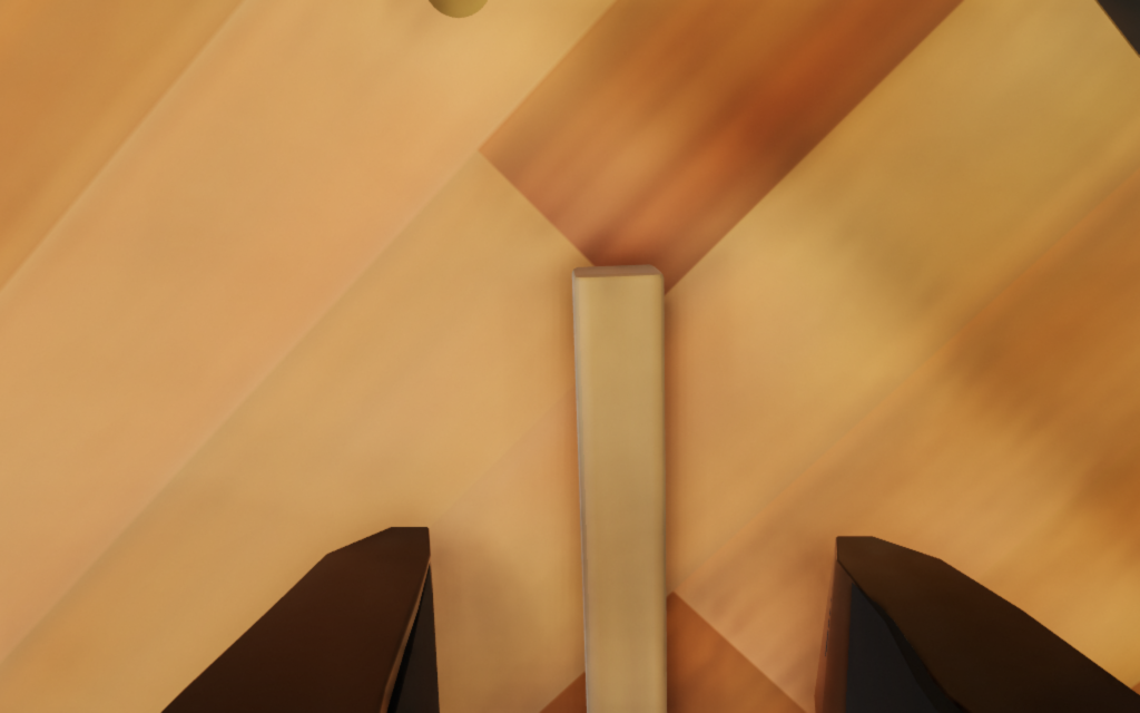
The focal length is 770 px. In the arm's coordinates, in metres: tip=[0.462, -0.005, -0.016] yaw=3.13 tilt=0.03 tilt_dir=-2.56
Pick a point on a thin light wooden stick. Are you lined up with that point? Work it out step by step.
Thin light wooden stick: pixel (621, 428)
Spot straight below the gripper: (622, 587)
Offset right in the image ~ -0.001 m
Offset up in the image ~ 0.021 m
Image right, in the arm's axes = (cos(yaw), sin(yaw)) = (cos(3.13), sin(3.13)) = (-1.000, 0.012)
Image up, in the arm's axes = (-sin(yaw), cos(yaw)) = (-0.012, -1.000)
Move = offset right * image right + offset up * image up = -0.001 * (-1.000, 0.012) + 0.021 * (-0.012, -1.000) = (0.001, -0.021) m
New position = tip + move = (0.462, -0.005) + (0.001, -0.021) = (0.463, -0.026) m
Length of the move = sqrt(0.001**2 + (-0.021)**2) = 0.021 m
Lined up (within 0.02 m)? 0.021 >= 0.02, so no
